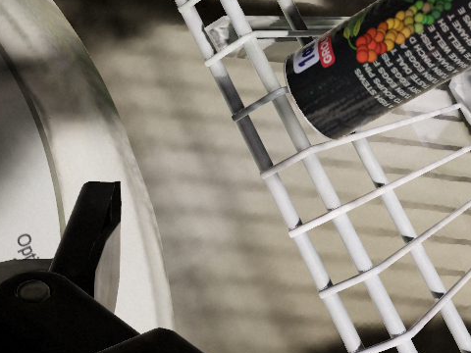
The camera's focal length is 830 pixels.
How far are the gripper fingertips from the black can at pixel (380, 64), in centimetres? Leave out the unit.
13.7
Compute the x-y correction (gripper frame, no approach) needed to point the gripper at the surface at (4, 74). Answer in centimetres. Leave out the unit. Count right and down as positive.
(-13.6, 5.8)
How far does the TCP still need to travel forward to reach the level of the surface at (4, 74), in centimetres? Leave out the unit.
28.7
